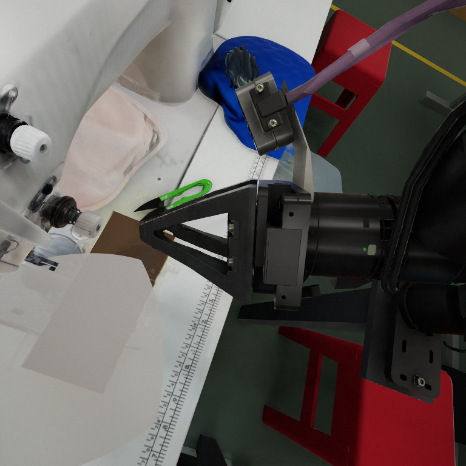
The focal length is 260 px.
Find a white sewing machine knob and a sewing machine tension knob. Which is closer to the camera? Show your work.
White sewing machine knob: at (26, 148), depth ≈ 11.4 cm
Sewing machine tension knob: at (90, 218), depth ≈ 18.7 cm
Depths: 11.4 < 18.7
Closer: white sewing machine knob
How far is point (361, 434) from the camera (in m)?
0.61
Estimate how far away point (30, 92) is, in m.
0.13
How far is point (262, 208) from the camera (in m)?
0.14
